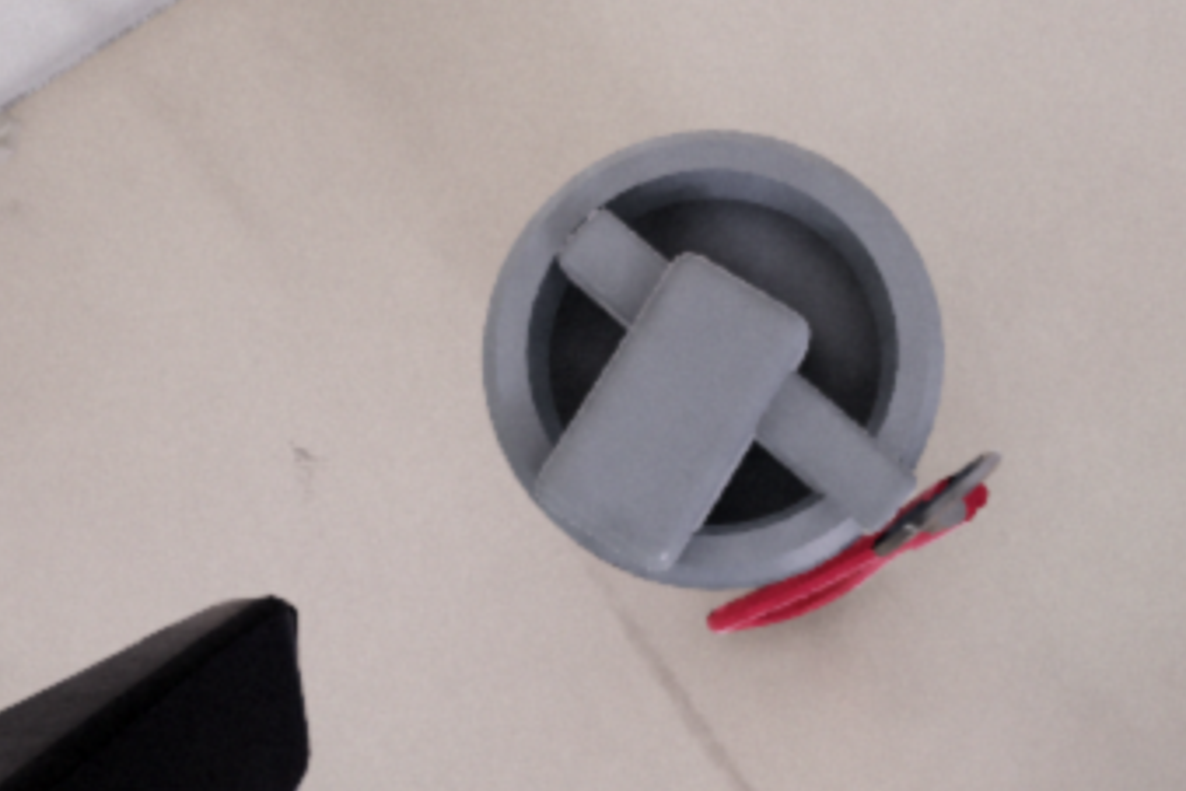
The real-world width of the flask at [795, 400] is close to 8 cm.
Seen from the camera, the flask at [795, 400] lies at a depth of 19 cm.
